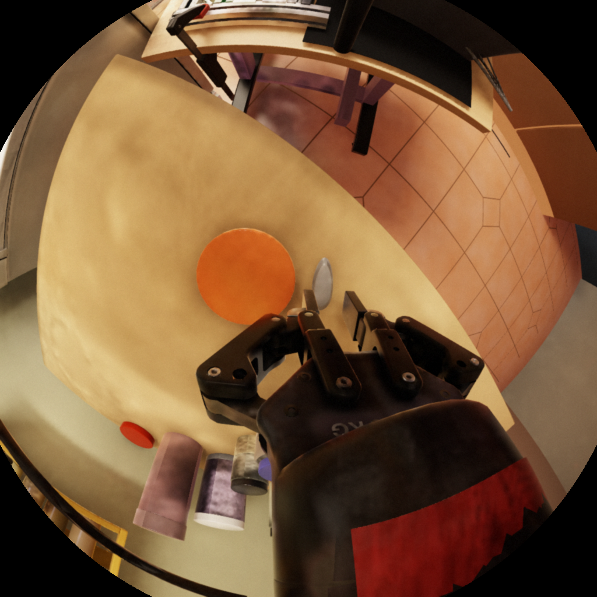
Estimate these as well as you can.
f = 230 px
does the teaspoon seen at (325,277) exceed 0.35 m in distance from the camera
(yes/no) No
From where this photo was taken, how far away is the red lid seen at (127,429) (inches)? About 11.2 in
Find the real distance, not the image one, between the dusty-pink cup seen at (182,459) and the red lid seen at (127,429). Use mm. About 133 mm
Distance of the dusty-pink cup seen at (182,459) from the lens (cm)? About 25.9 cm
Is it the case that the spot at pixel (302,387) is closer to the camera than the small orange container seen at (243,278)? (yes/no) Yes
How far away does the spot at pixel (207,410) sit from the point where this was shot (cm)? About 8.2 cm
